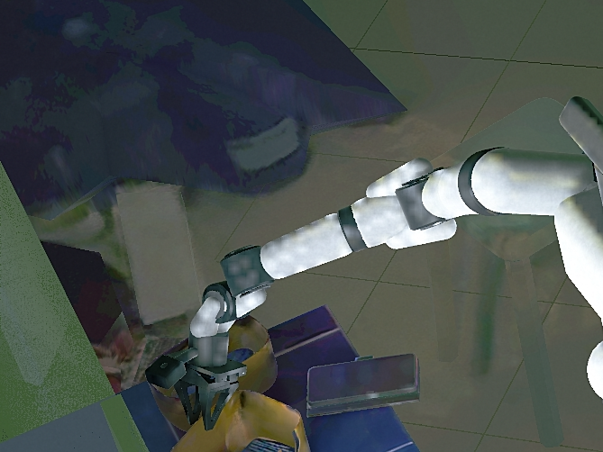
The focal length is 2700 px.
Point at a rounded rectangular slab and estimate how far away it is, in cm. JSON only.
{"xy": [332, 384], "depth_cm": 399.5}
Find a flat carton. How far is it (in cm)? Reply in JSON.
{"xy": [166, 289], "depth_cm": 546.4}
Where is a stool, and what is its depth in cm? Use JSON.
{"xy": [493, 232], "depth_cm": 470.2}
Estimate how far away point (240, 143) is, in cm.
568.3
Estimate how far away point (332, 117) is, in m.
5.766
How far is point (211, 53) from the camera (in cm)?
575.3
